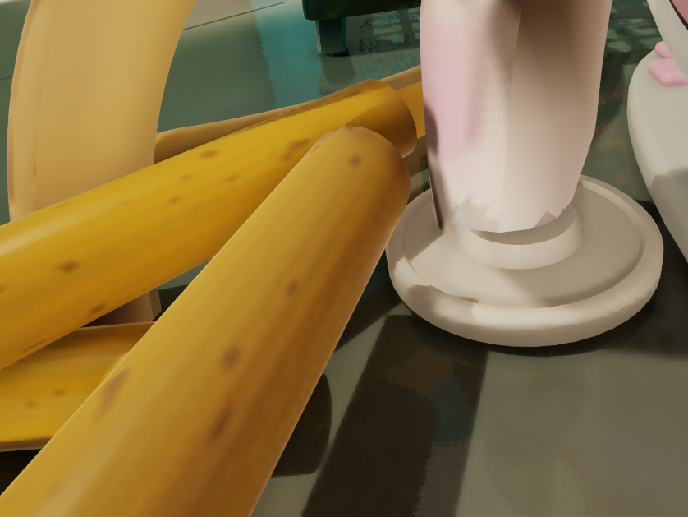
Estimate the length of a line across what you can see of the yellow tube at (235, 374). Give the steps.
Real size ~ 1.9 cm
Edges: (165, 311), (294, 427)
Size in pixels = sqrt((294 - 165)**2 + (427 - 311)**2) = 173 px
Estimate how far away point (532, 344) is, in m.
0.102
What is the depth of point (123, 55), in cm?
9.9
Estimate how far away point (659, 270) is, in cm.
10.9
